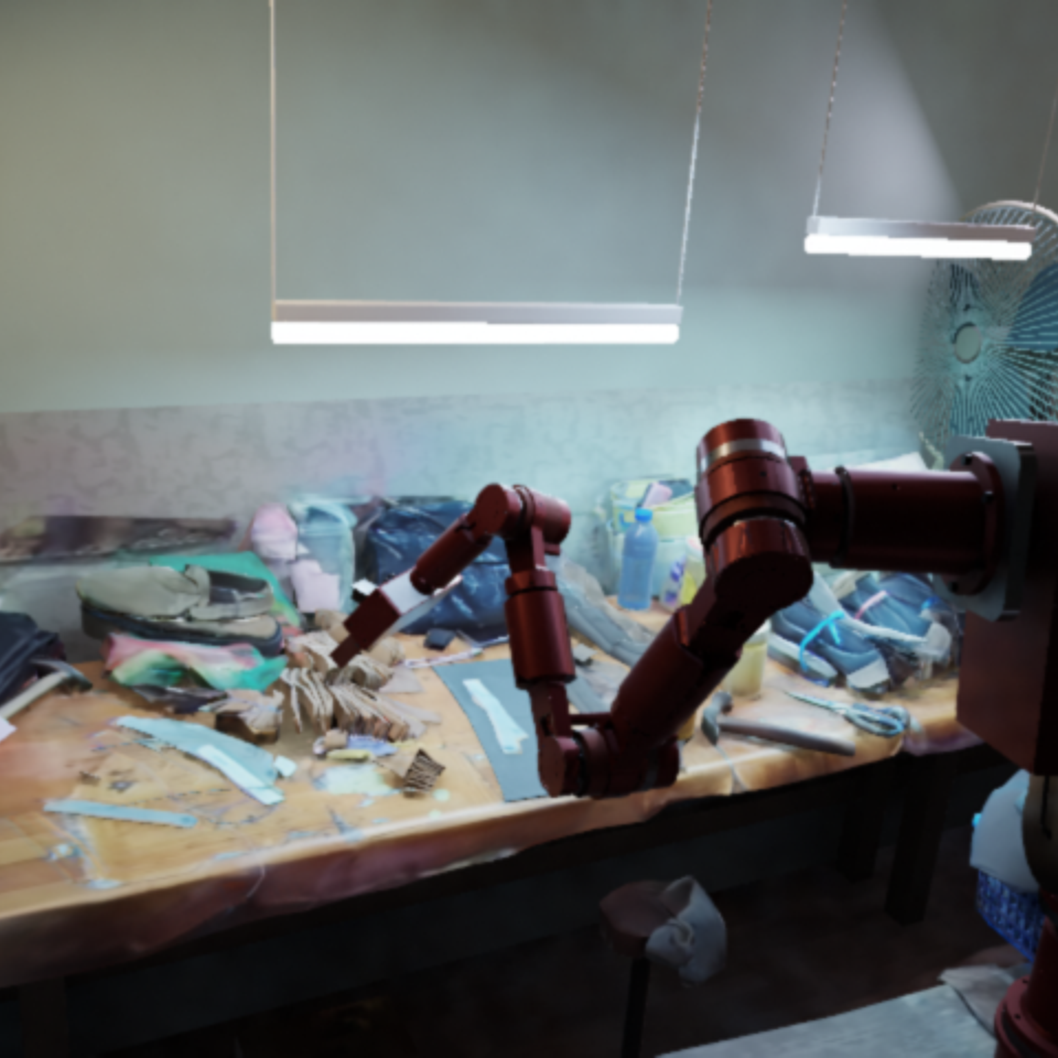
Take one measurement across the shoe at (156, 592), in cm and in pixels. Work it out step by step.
Actual span ≈ 28.4 cm
Endpoints: (77, 592), (273, 592)
Span in pixels = 273 - 77 = 196 px
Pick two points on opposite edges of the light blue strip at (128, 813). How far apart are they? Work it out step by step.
Actual span ≈ 18.4 cm
Endpoints: (48, 803), (195, 823)
Span in pixels = √((195 - 48)² + (823 - 803)²) = 148 px
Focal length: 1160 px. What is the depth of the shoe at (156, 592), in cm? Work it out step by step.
Depth = focal length · actual span / span in pixels = 1160 · 28.4 / 196 = 168.1 cm
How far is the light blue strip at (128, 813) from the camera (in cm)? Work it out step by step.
Depth = focal length · actual span / span in pixels = 1160 · 18.4 / 148 = 144.2 cm
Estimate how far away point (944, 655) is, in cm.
185.1
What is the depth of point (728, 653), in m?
1.05
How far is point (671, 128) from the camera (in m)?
2.02
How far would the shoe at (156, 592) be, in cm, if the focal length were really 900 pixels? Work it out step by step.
Depth = focal length · actual span / span in pixels = 900 · 28.4 / 196 = 130.4 cm
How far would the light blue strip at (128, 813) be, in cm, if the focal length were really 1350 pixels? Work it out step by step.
Depth = focal length · actual span / span in pixels = 1350 · 18.4 / 148 = 167.8 cm
